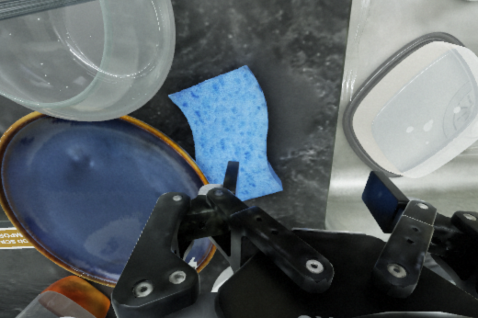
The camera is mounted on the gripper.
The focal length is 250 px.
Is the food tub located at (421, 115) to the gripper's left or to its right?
right
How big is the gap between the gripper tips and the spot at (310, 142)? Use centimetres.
about 8.4 cm
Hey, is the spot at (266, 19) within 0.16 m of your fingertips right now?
yes
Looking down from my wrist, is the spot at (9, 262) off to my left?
yes
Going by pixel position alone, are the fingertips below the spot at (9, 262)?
no
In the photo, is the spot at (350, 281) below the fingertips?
yes
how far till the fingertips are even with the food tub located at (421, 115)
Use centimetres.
about 17.0 cm
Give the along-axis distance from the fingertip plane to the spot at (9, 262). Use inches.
about 2.8 in
